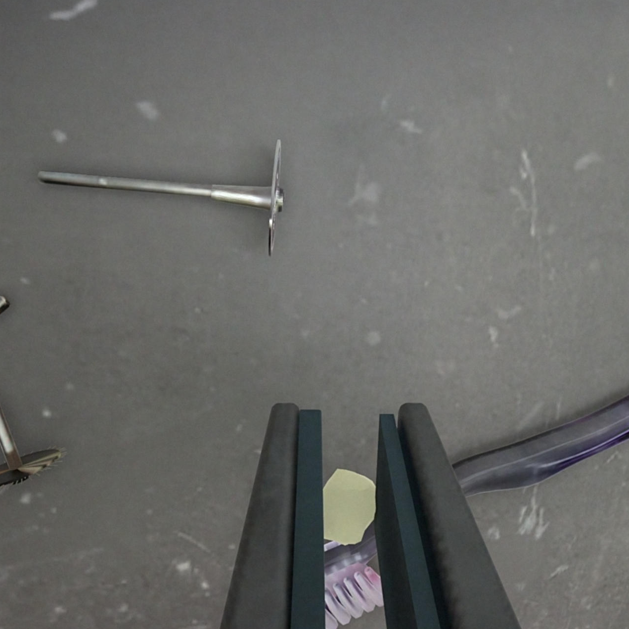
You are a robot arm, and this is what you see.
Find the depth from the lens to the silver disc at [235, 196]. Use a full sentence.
Measured from the camera, the silver disc at [235, 196] is 109 mm away.
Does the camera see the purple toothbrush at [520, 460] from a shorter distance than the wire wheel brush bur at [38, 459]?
No.
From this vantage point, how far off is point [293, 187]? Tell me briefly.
The image puts point [293, 187] at a depth of 123 mm.
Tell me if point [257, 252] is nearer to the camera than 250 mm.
Yes.
